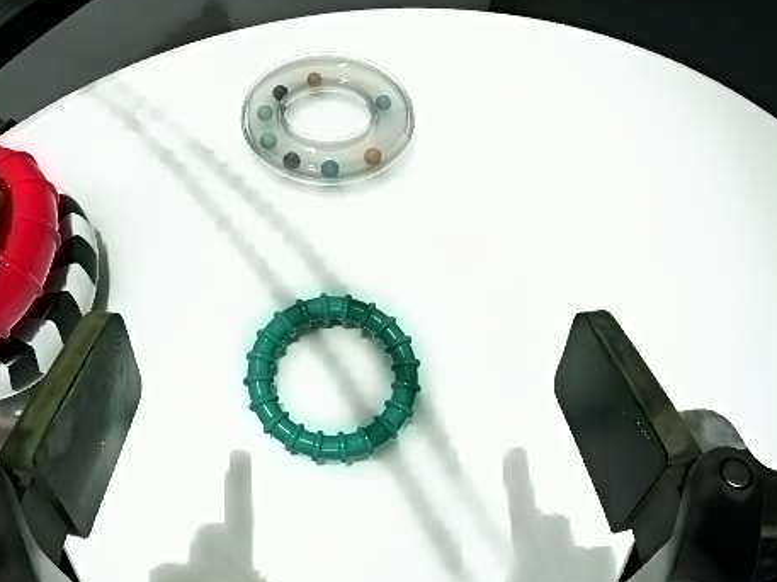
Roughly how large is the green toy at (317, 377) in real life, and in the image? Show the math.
True size ≈ 6.0 cm
Opposite edges: (243, 377), (417, 377)
Size in the image = 417 - 243 = 174 px
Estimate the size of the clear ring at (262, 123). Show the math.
True size ≈ 8.0 cm
Opposite edges: (241, 118), (414, 118)
Size in the image = 414 - 241 = 173 px
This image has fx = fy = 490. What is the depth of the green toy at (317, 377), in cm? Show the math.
Depth = focal length · true size / size in the image = 490 · 6.0 / 174 = 16.9 cm
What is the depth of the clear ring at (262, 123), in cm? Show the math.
Depth = focal length · true size / size in the image = 490 · 8.0 / 173 = 22.7 cm
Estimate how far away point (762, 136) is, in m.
0.268
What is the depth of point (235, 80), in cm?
26.3
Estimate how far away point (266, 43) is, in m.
0.283
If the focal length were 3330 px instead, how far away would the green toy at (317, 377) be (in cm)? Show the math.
Depth = focal length · true size / size in the image = 3330 · 6.0 / 174 = 114.8 cm
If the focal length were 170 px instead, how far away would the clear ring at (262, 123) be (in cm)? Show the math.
Depth = focal length · true size / size in the image = 170 · 8.0 / 173 = 7.9 cm
